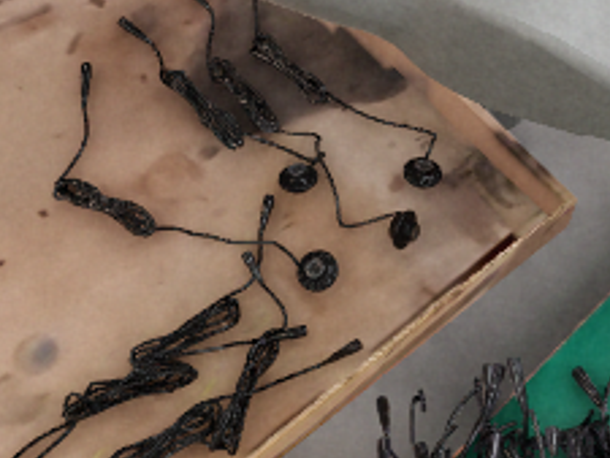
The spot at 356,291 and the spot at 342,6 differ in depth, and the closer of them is the spot at 342,6.
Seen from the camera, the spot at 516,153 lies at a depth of 924 millimeters.
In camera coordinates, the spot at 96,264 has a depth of 940 millimeters.
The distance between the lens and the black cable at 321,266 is 897 millimeters.
